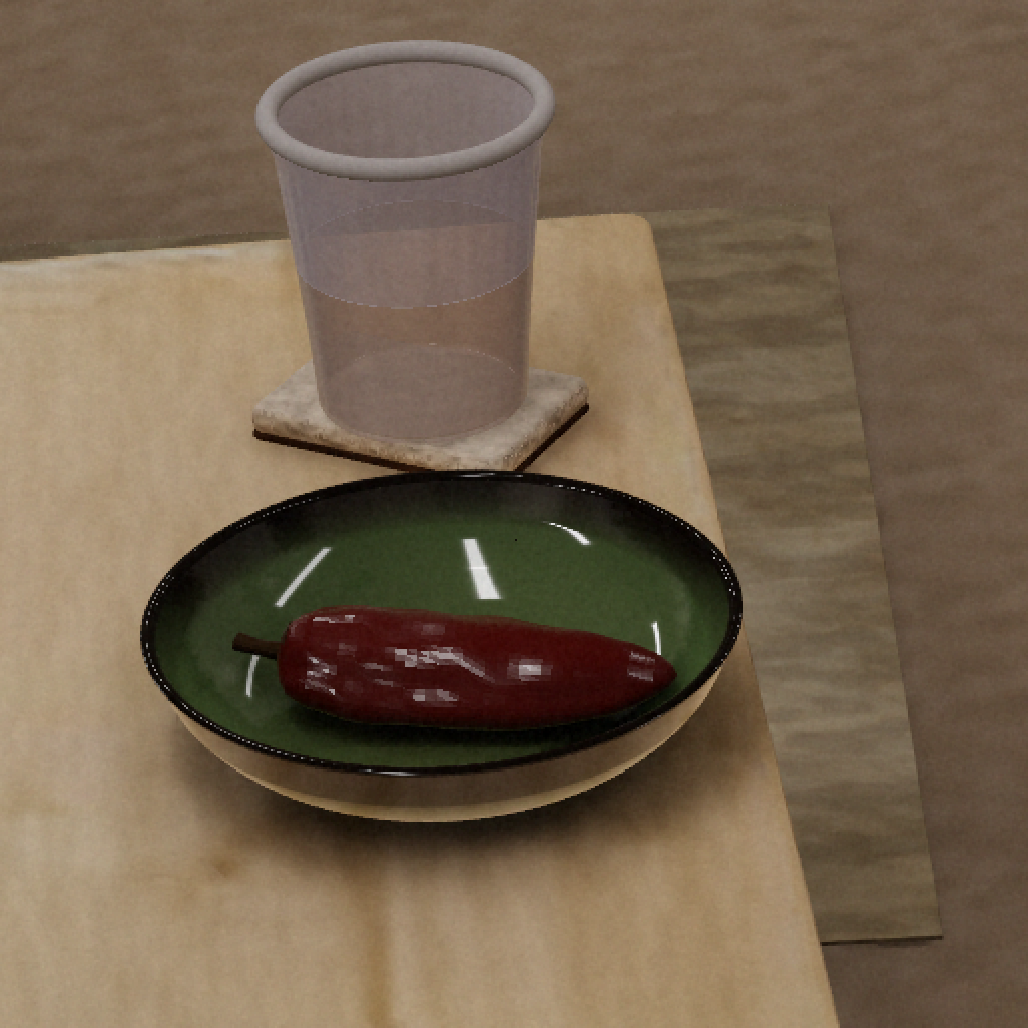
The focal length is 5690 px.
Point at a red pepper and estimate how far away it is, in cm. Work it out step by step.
Location: (383, 658)
Opposite edges: (267, 658), (668, 685)
Span in pixels = √((668 - 267)² + (685 - 658)²) = 402 px
Real span ≈ 13.5 cm
Depth = focal length · real span / span in pixels = 5690 · 13.5 / 402 = 191.1 cm
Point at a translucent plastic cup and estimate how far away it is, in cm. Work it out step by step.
Location: (407, 355)
Opposite edges: (389, 42), (479, 432)
Span in pixels = √((479 - 389)² + (432 - 42)²) = 400 px
Real span ≈ 14.6 cm
Depth = focal length · real span / span in pixels = 5690 · 14.6 / 400 = 207.7 cm
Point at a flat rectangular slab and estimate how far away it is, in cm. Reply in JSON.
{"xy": [309, 421], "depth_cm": 206.6}
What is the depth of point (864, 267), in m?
3.15
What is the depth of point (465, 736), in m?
1.88
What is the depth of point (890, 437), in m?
2.98
